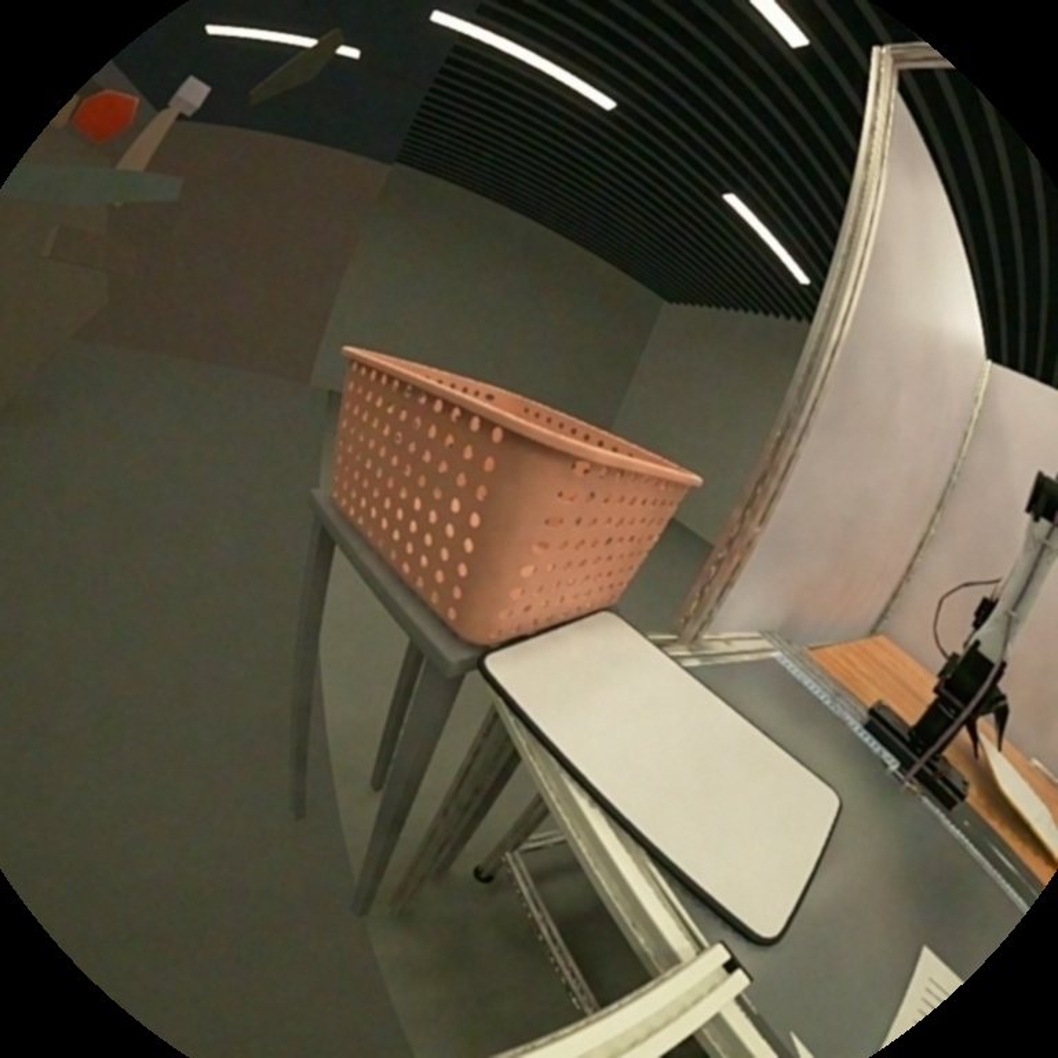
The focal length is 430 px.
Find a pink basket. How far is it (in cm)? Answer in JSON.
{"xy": [521, 557], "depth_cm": 28.2}
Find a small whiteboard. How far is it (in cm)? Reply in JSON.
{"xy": [690, 817], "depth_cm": 21.5}
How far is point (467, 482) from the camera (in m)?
0.287
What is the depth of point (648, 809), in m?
0.214
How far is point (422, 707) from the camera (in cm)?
34.1
